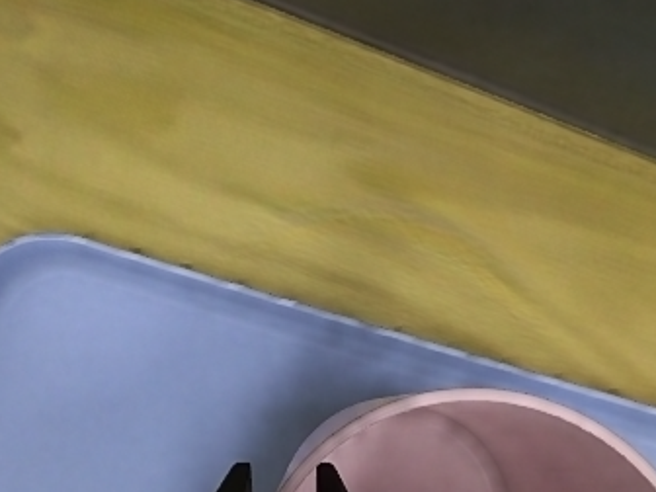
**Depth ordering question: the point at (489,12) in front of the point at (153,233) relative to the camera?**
Yes.

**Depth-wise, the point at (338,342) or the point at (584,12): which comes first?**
point at (584,12)

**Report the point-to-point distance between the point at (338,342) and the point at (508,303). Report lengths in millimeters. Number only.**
62

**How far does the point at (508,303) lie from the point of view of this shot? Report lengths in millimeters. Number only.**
214

